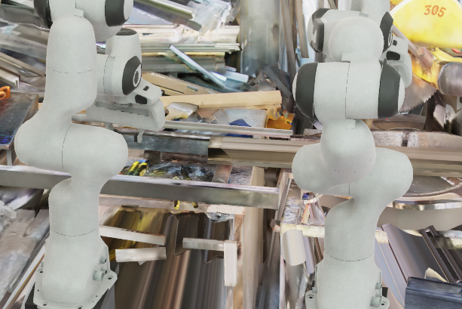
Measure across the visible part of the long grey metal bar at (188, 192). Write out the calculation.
Actual size ≈ 40.9 cm
Opposite edges: (116, 195), (283, 189)
Apparent size = √((283 - 116)² + (195 - 189)²) = 167 px
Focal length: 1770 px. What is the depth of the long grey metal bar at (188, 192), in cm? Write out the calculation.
Depth = focal length · actual size / apparent size = 1770 · 40.9 / 167 = 433.5 cm
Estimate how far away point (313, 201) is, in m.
4.245
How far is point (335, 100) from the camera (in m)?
3.467
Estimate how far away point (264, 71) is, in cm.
485.2
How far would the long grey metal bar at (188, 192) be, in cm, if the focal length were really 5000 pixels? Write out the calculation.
Depth = focal length · actual size / apparent size = 5000 · 40.9 / 167 = 1224.6 cm
